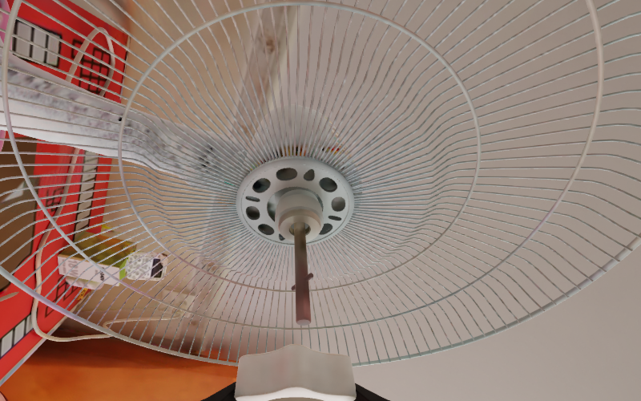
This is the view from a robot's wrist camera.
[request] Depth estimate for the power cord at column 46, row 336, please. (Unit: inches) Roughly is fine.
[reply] About 19in
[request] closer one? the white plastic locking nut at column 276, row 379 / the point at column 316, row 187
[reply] The white plastic locking nut at column 276, row 379
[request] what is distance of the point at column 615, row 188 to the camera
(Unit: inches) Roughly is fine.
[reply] About 7in
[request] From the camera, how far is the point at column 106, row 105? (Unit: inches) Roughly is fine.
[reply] About 8in
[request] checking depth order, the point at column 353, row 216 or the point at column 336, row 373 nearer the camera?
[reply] The point at column 336, row 373
